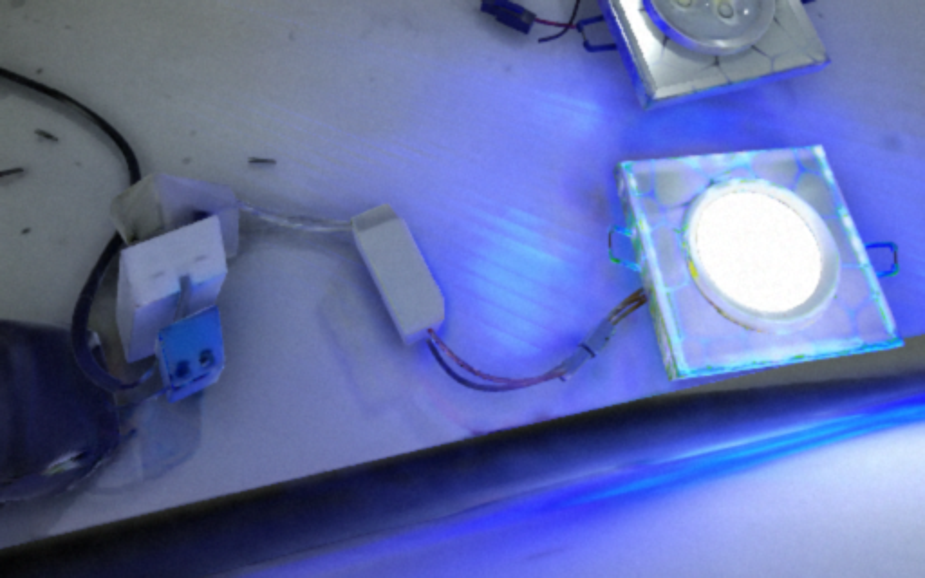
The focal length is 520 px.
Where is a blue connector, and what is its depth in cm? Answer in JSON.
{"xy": [203, 349], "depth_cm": 14.6}
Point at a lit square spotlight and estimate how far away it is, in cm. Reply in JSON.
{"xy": [728, 282], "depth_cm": 18.0}
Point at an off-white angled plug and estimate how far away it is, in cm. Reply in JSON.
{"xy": [188, 251], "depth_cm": 14.3}
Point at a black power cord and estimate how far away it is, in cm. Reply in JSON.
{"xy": [87, 365], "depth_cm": 13.9}
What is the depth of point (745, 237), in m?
0.187
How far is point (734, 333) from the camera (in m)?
0.176
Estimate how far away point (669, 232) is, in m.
0.186
